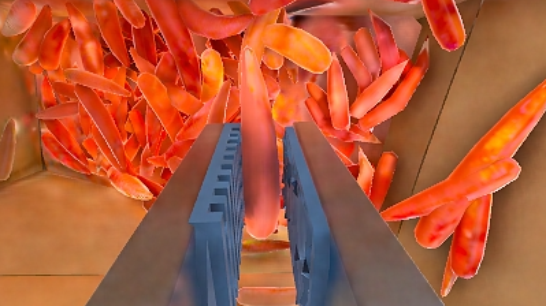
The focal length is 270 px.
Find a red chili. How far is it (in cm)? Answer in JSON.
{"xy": [264, 187], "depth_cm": 7.0}
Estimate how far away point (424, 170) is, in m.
0.130
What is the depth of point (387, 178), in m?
0.146
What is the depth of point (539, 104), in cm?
8.3
